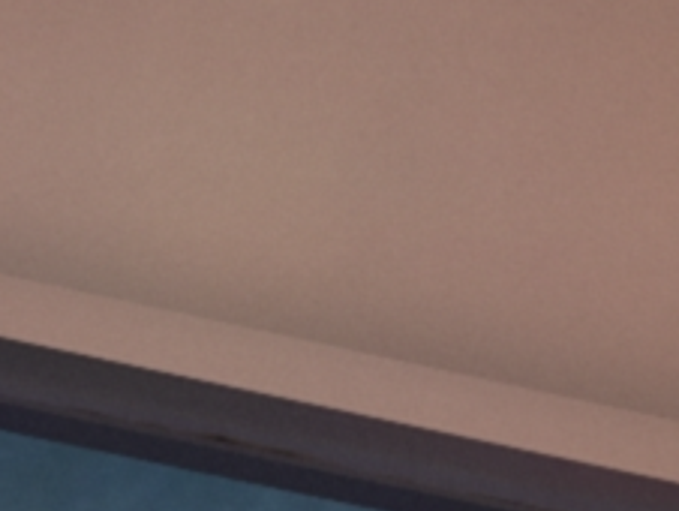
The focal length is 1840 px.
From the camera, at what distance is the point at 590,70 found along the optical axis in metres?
0.134

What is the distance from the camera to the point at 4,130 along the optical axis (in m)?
0.131

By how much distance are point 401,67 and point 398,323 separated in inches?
0.74

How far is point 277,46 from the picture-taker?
0.431 feet

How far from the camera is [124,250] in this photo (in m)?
0.133

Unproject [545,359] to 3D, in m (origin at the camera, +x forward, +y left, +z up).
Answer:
(0.138, -0.015, -0.008)

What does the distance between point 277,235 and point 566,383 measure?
2.4cm

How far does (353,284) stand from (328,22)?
0.019m

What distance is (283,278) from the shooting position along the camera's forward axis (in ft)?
0.443

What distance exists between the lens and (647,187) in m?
0.136

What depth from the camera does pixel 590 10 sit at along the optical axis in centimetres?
13.3

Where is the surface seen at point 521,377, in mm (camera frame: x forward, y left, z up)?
(138, -13, -9)

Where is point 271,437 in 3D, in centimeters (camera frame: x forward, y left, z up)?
(11.0, 0.4, -1.1)

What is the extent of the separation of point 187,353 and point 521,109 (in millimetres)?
30

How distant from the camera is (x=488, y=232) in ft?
0.444

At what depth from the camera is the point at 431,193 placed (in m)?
0.135
